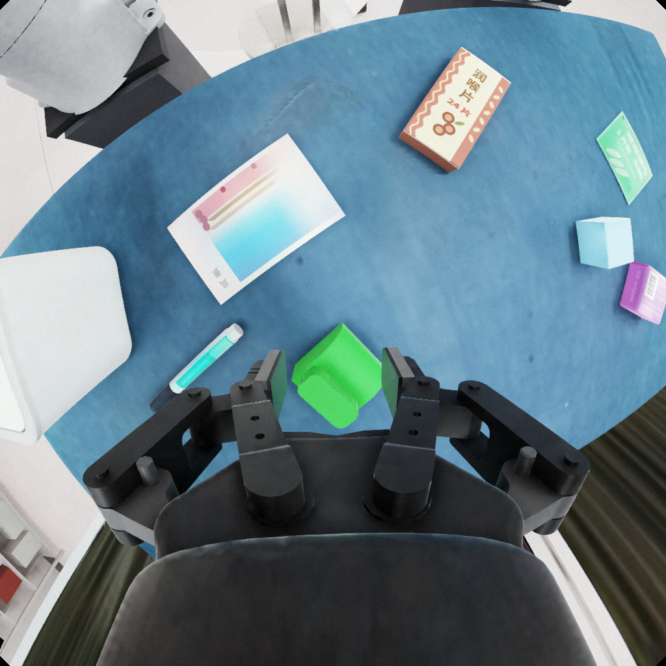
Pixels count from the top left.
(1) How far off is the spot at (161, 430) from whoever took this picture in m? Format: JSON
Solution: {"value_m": 0.084}
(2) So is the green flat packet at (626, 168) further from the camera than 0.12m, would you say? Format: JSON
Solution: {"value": true}
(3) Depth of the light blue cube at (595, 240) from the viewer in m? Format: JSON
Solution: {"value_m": 0.245}
